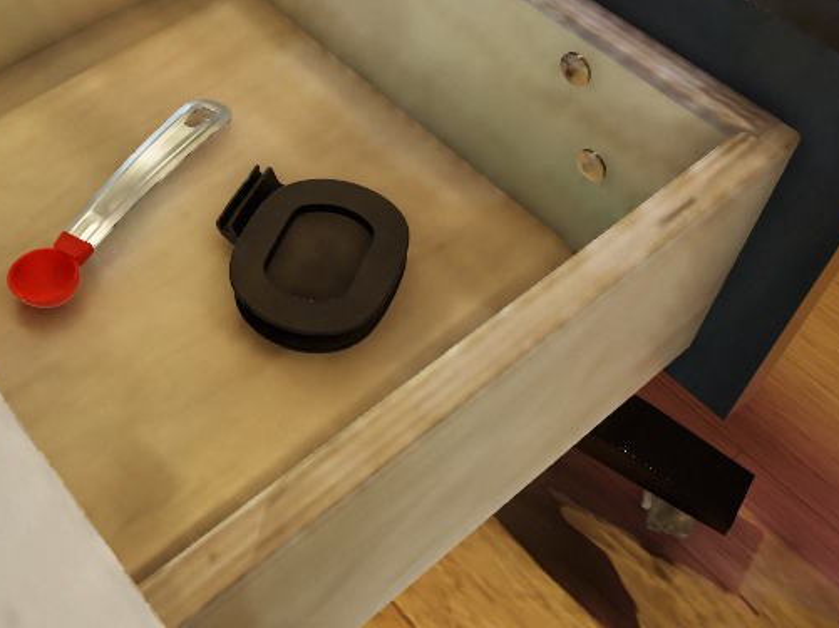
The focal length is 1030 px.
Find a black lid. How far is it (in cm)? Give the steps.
Pixel: (325, 275)
Edge pixels: (233, 250), (401, 281)
Apparent size = √((401 − 233)² + (281 − 250)²) = 171 px
Real size ≈ 5.6 cm
Depth = focal length × real size / apparent size = 1030 × 5.6 / 171 = 33.7 cm
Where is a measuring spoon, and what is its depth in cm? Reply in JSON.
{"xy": [30, 278], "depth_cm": 35.1}
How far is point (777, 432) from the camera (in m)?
1.132
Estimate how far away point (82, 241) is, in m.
0.350
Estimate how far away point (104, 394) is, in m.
0.328
